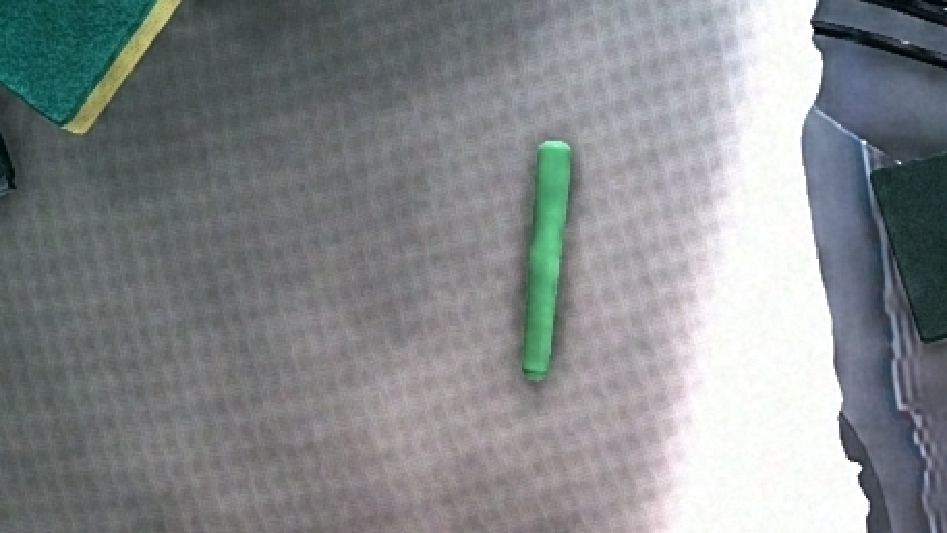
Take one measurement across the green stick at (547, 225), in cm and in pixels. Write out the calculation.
Actual size ~ 9.4 cm
Opposite edges: (535, 379), (555, 141)
Size in the image = sqrt((555 - 535)**2 + (379 - 141)**2) = 239 px
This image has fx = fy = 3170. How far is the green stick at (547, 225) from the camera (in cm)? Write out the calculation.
Distance from the camera = focal length * actual size / size in the image = 3170 * 9.4 / 239 = 124.7 cm
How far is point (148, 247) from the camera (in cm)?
127.8
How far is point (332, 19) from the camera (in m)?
1.274
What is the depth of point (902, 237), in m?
1.738
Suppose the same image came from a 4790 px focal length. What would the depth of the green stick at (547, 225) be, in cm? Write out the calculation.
Distance from the camera = focal length * actual size / size in the image = 4790 * 9.4 / 239 = 188.4 cm
